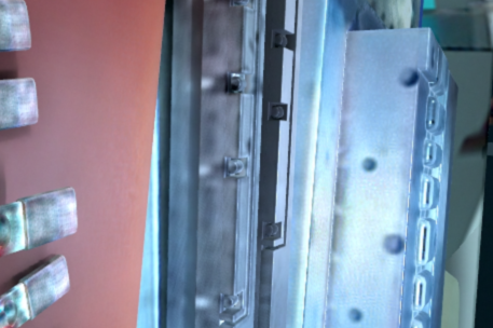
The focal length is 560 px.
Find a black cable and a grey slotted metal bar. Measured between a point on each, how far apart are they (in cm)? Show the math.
Black cable: pixel (11, 17), depth: about 9.0 cm
Grey slotted metal bar: pixel (236, 51), depth: about 13.4 cm
Difference across the image: about 3.8 cm
Depth difference = 13.4 - 9.0 = 4.4 cm
Total distance = sqrt(difference across the image^2 + depth difference^2) = sqrt(3.8^2 + 4.4^2) = 5.8 cm
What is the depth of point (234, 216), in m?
0.138
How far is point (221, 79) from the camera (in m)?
0.136
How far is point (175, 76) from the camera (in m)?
0.146
